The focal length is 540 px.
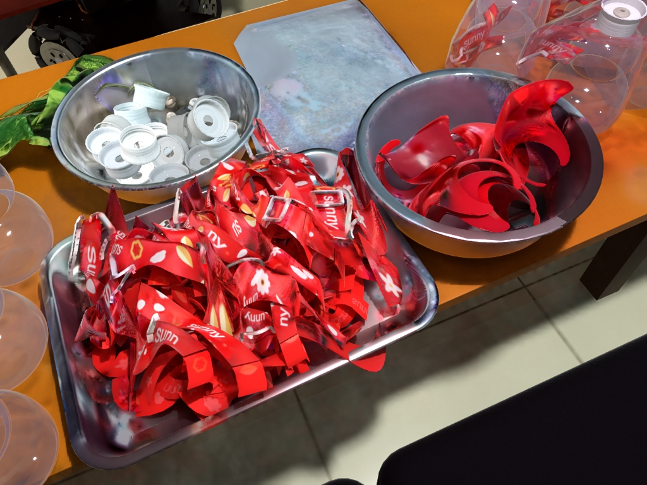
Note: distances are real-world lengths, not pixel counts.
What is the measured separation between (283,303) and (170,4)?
3.114 feet

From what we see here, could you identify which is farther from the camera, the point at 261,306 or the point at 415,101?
the point at 415,101

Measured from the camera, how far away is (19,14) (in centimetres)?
118.8

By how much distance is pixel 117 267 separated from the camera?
1.676 feet

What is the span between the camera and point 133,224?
612 mm

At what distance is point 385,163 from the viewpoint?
66.9cm

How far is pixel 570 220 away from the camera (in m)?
0.520

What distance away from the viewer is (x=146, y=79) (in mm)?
746

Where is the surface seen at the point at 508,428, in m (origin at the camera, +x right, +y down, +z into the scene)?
(0.171, 0.172, 0.501)

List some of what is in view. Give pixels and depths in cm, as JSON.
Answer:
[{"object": "red strap", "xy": [136, 250], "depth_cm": 51.3}]

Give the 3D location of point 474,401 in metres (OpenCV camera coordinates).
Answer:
(0.223, 0.235, 0.799)

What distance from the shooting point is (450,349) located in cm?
84.8

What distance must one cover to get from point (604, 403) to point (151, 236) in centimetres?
46.7

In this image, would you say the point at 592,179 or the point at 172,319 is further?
the point at 592,179

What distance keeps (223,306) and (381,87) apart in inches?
16.00

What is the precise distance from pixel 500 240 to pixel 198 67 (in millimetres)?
470

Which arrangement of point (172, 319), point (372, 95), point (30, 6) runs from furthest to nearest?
point (30, 6)
point (372, 95)
point (172, 319)

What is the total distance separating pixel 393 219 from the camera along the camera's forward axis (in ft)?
1.936
